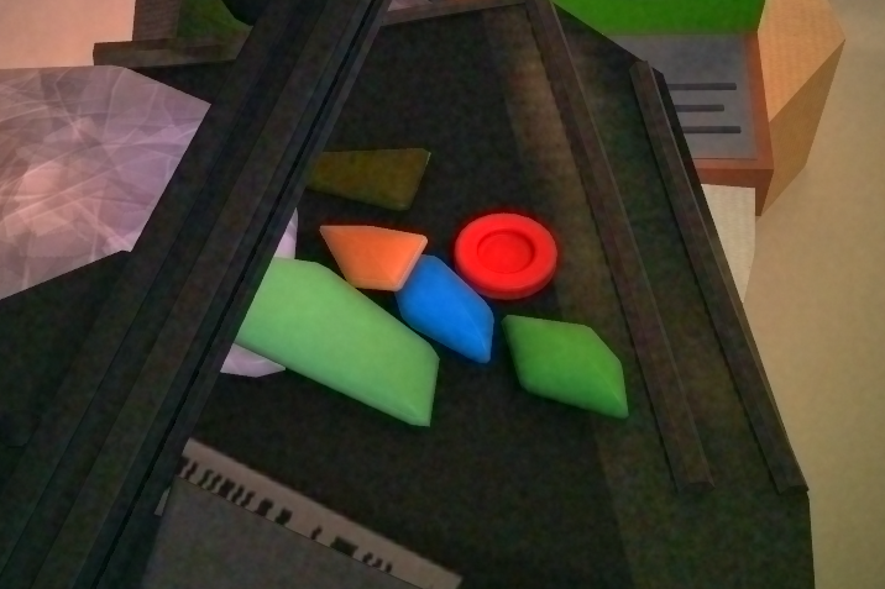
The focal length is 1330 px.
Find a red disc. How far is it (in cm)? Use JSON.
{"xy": [529, 258], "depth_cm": 41.8}
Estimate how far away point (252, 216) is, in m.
0.254
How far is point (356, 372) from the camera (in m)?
0.386
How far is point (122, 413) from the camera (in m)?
0.229
